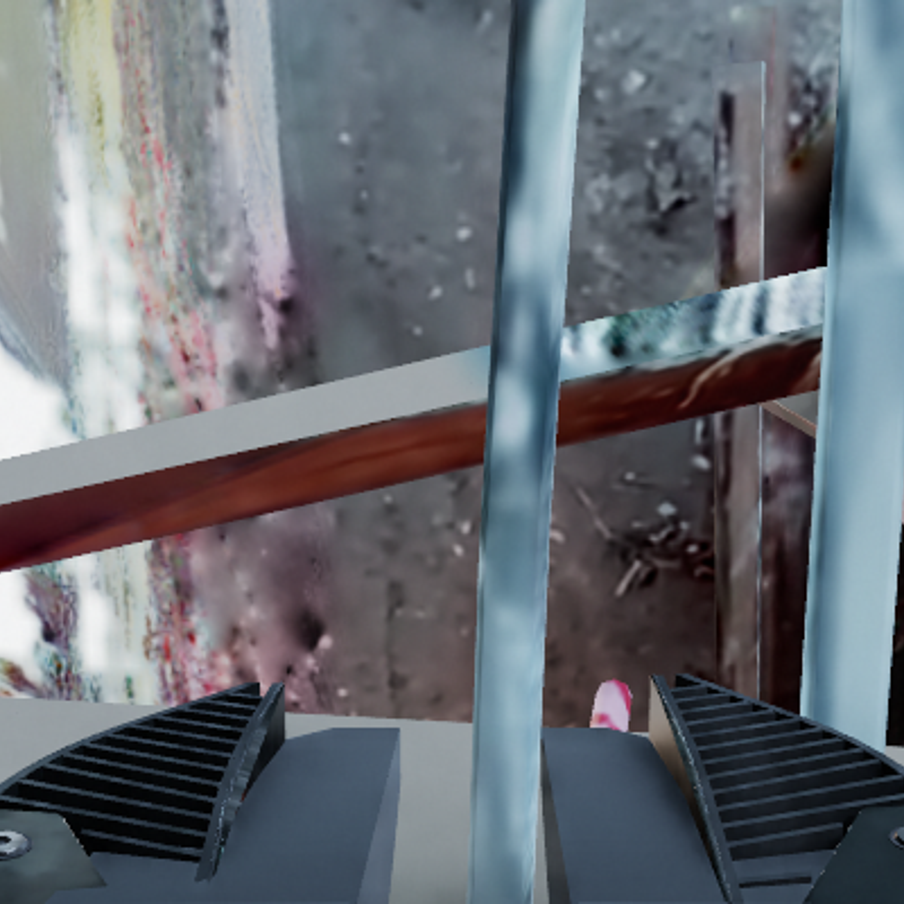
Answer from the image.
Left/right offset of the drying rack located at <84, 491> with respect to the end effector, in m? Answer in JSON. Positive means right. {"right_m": -0.093}
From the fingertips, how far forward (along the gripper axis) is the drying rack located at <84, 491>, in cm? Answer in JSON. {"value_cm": 16.3}
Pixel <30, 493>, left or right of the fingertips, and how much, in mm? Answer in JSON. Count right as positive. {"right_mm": -104}
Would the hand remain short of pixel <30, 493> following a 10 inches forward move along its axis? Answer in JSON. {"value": false}
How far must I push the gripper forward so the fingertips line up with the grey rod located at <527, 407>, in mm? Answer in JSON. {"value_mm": 20}
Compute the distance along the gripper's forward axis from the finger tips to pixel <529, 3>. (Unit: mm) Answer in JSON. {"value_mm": 20}
